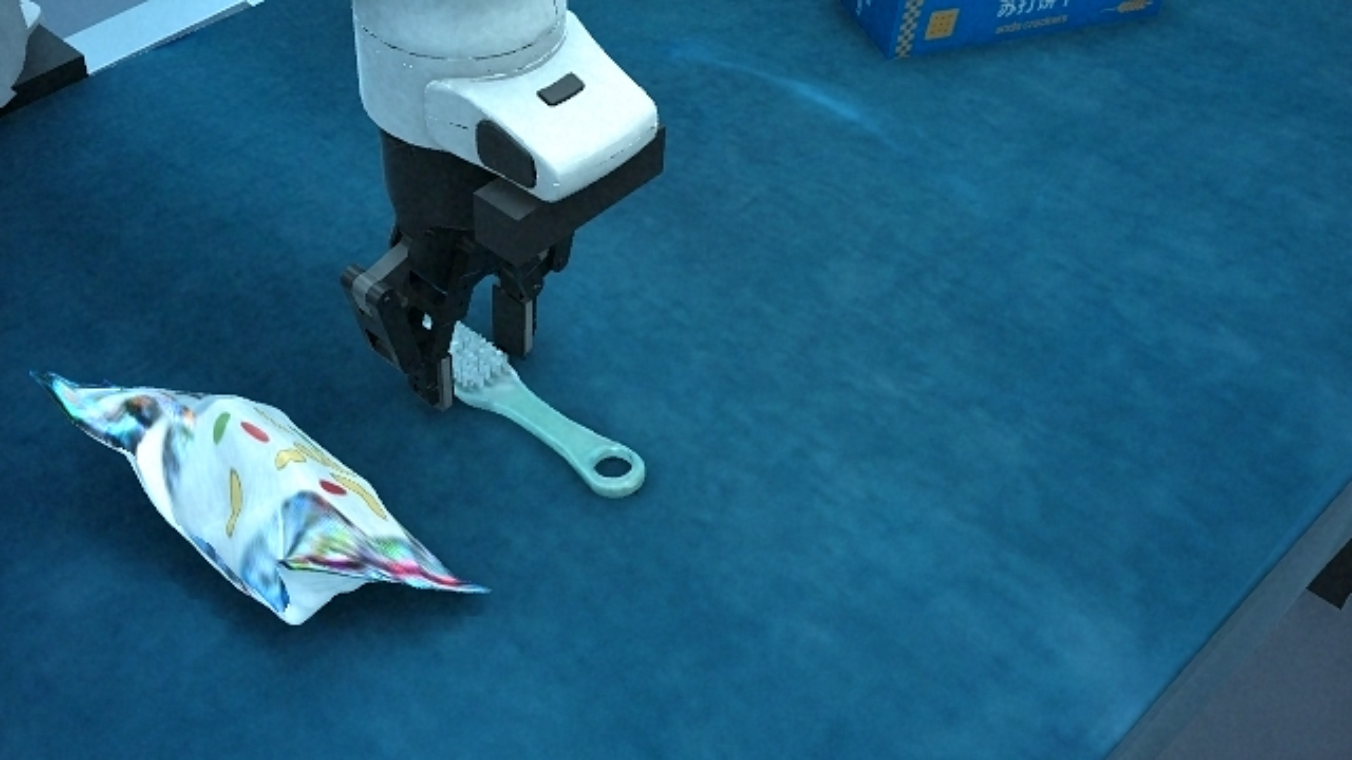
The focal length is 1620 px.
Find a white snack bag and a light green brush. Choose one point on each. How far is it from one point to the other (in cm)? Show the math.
White snack bag: pixel (303, 549), depth ≈ 66.5 cm
Light green brush: pixel (493, 383), depth ≈ 81.5 cm
Gap in the image plane ≈ 9.2 cm
Depth gap = 81.5 - 66.5 = 15.0 cm
Distance = √(gap in the image plane² + depth gap²) = √(9.2² + 15.0²) = 17.6 cm
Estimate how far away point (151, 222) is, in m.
0.896
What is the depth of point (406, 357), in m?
0.749
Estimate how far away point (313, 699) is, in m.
0.686
